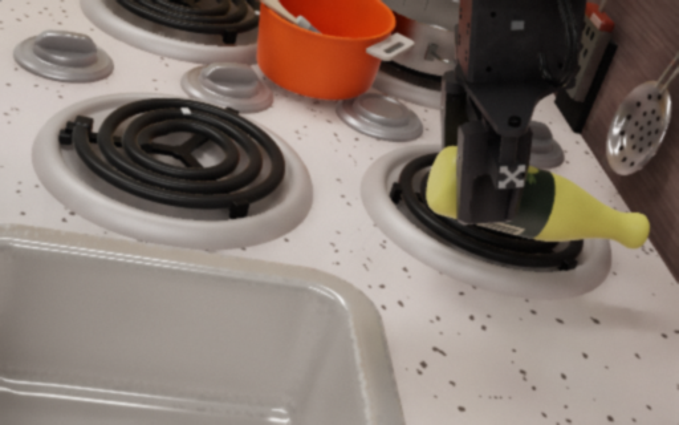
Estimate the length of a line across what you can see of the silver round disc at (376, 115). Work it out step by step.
Real span ≈ 5.5 cm
Opposite edges: (335, 105), (422, 127)
Apparent span = sqrt((422 - 335)^2 + (127 - 105)^2) = 90 px
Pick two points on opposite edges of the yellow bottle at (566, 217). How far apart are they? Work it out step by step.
Real span ≈ 2.8 cm
Opposite edges: (560, 241), (575, 183)
Apparent span = sqrt((575 - 560)^2 + (241 - 183)^2) = 60 px
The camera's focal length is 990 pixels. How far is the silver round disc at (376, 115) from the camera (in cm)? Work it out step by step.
Depth = focal length * real span / apparent span = 990 * 5.5 / 90 = 60.5 cm
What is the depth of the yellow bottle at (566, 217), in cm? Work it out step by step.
Depth = focal length * real span / apparent span = 990 * 2.8 / 60 = 46.2 cm
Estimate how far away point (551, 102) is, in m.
0.707
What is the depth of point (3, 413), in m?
0.419
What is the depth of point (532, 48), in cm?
40.3
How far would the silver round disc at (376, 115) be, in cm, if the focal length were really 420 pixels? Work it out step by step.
Depth = focal length * real span / apparent span = 420 * 5.5 / 90 = 25.7 cm
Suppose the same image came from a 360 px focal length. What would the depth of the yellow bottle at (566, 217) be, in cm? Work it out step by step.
Depth = focal length * real span / apparent span = 360 * 2.8 / 60 = 16.8 cm
